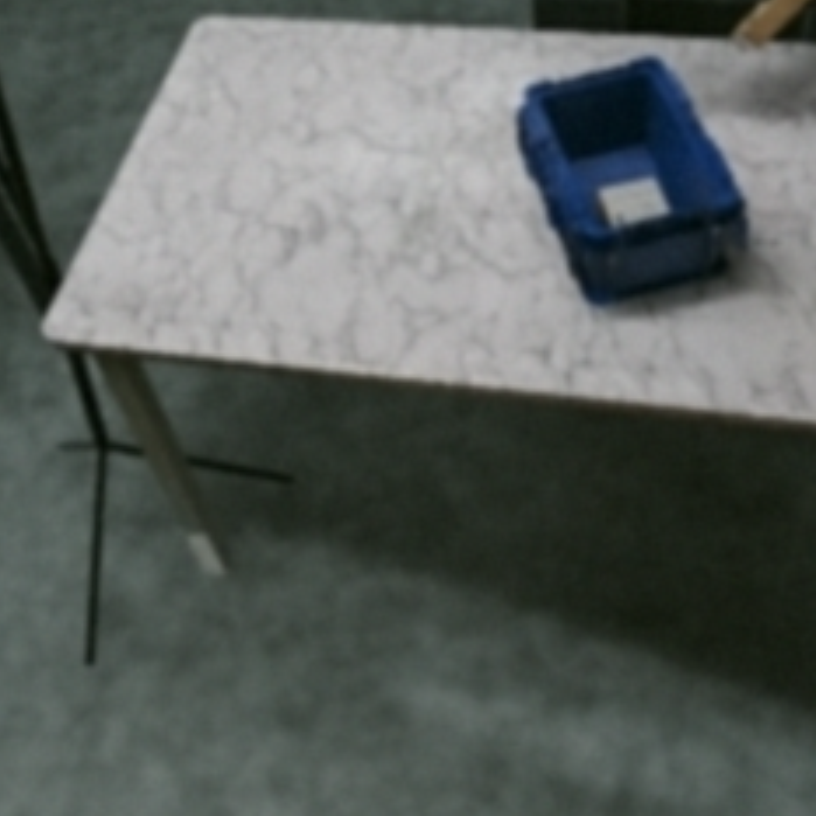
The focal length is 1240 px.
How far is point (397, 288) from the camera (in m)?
1.67
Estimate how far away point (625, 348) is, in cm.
157.0
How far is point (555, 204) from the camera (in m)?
1.60
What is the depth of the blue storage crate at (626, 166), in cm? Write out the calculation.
Real size: about 32.2 cm
Edge pixels: (586, 73), (678, 286)
Size in the image = sqrt((678 - 586)^2 + (286 - 73)^2) = 232 px
Distance = focal length * real size / size in the image = 1240 * 32.2 / 232 = 172.1 cm
